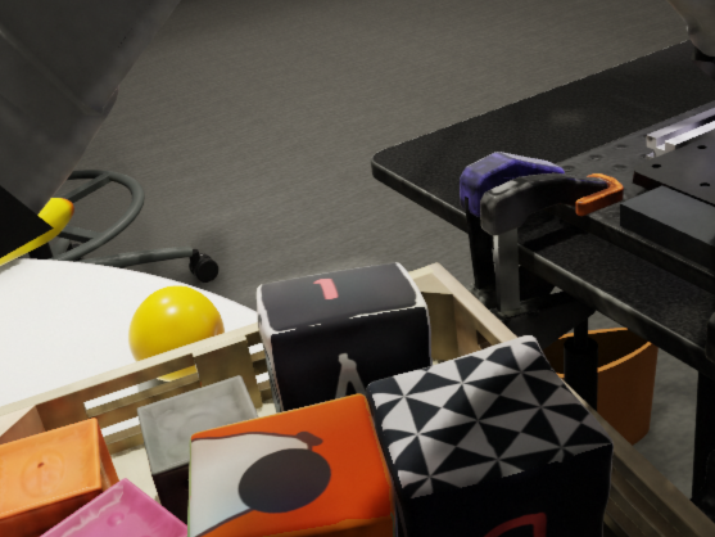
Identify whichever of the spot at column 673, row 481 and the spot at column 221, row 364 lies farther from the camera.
spot at column 673, row 481

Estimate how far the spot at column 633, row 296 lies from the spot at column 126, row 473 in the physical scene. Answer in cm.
30.0

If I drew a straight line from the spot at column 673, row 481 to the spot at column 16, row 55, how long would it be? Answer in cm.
142.3

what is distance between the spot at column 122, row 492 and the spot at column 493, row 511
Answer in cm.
16.5

